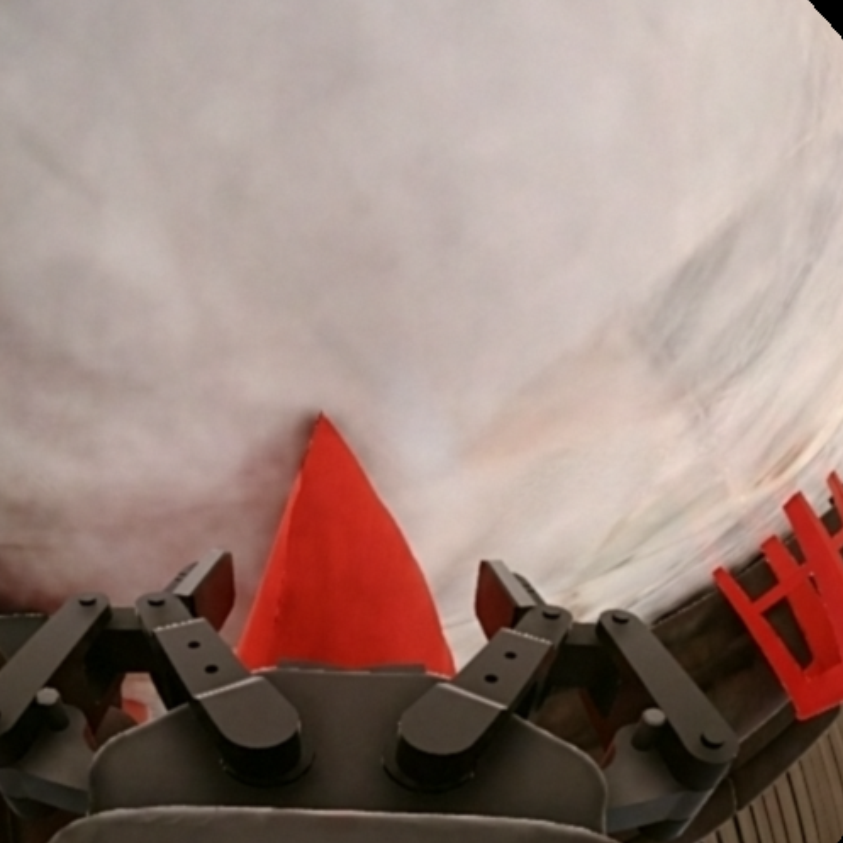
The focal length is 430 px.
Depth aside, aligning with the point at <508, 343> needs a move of 2.4 inches right and 3.3 inches up.
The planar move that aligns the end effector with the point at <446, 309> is 1.3 inches right and 3.7 inches up.
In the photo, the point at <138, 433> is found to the left of the gripper.
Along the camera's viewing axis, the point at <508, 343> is 6.4 inches out.
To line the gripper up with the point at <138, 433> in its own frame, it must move 2.0 inches up.
